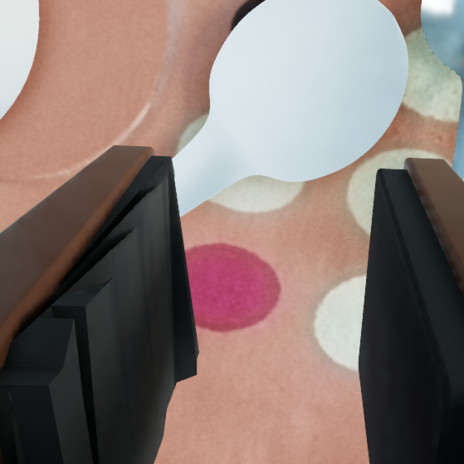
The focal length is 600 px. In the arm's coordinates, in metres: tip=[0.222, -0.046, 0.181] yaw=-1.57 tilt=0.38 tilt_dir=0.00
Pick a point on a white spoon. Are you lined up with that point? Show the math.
White spoon: pixel (287, 78)
Going straight down, the gripper lands at: (291, 223)
Offset right in the picture ≈ -0.003 m
Offset up in the picture ≈ 0.047 m
Picture right, in the arm's axes = (cos(yaw), sin(yaw)) = (cos(-1.57), sin(-1.57)) = (0.001, -1.000)
Picture up, in the arm's axes = (-sin(yaw), cos(yaw)) = (1.000, 0.001)
Move = offset right * picture right + offset up * picture up = -0.003 * (0.001, -1.000) + 0.047 * (1.000, 0.001) = (0.047, 0.003) m
Target = tip + move = (0.222, -0.046) + (0.047, 0.003) = (0.269, -0.043) m
Length of the move = sqrt(0.047^2 + 0.003^2) = 0.047 m
Lined up (within 0.02 m)? 0.047 >= 0.02, so no
